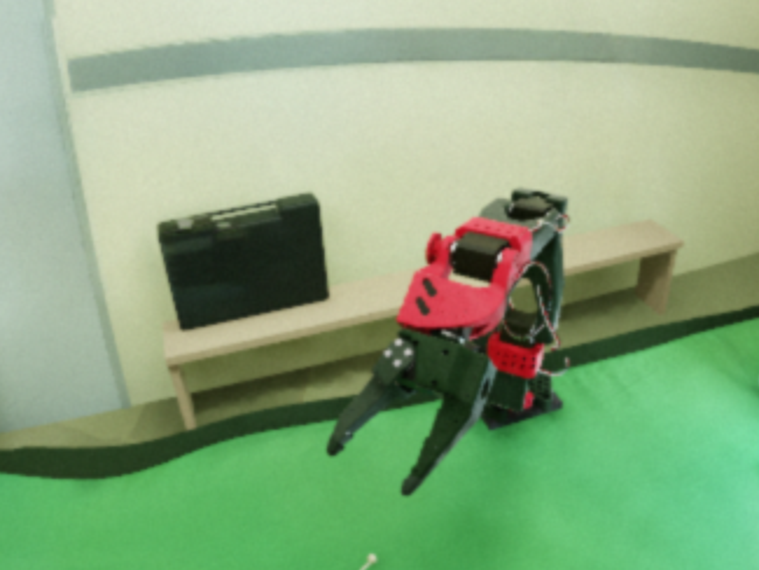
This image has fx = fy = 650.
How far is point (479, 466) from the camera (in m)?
0.642
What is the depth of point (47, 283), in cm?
168.5
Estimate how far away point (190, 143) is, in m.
1.606
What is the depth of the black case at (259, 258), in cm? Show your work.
Actual size ≈ 41.3 cm
Edge pixels: (168, 277), (324, 246)
Apparent size = sqrt((324 - 168)^2 + (277 - 246)^2) = 159 px
Distance from the camera = focal length * actual size / apparent size = 650 * 41.3 / 159 = 168.8 cm
